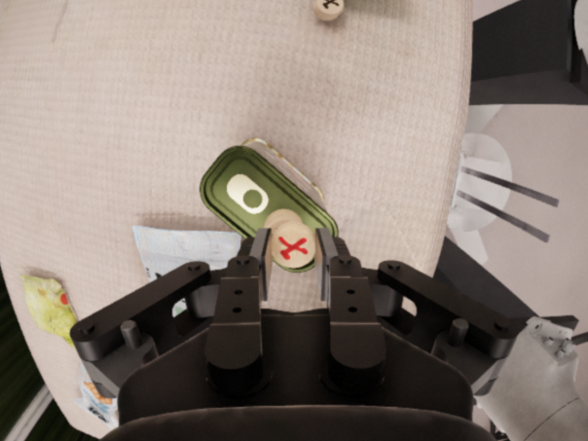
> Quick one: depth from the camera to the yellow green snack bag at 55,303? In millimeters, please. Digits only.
307
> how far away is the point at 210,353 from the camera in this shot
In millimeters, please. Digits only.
58
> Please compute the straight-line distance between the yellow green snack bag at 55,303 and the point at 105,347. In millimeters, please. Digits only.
364
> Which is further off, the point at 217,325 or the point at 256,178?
point at 256,178
